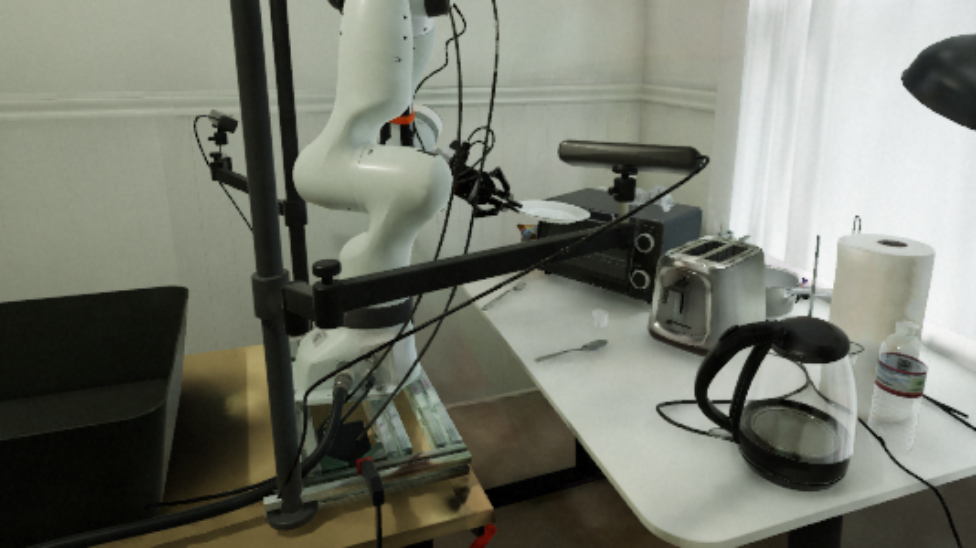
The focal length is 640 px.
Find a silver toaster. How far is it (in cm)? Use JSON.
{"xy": [704, 284], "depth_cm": 122.5}
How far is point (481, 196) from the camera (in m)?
1.450
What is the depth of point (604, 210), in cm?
156.4
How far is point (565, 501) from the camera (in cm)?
195.0
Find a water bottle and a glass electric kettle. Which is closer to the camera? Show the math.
Water bottle: at (892, 364), depth: about 93.1 cm
Glass electric kettle: at (808, 402), depth: about 83.6 cm
Depths: 83.6 < 93.1
Closer: glass electric kettle
